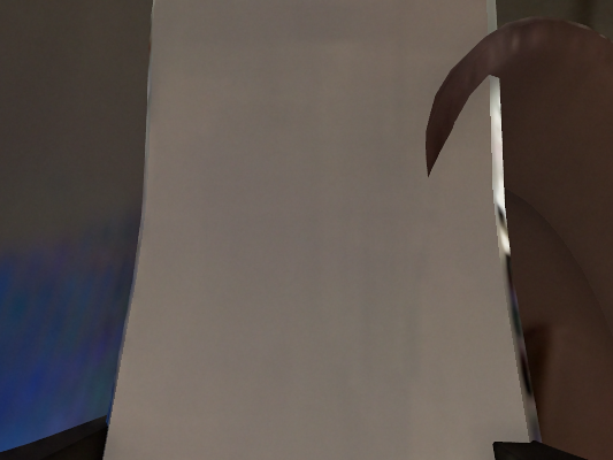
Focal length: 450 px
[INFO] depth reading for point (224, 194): 9 centimetres
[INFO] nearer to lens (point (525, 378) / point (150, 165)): Point (525, 378)
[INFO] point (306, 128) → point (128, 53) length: 8 centimetres
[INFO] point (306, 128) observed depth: 9 centimetres
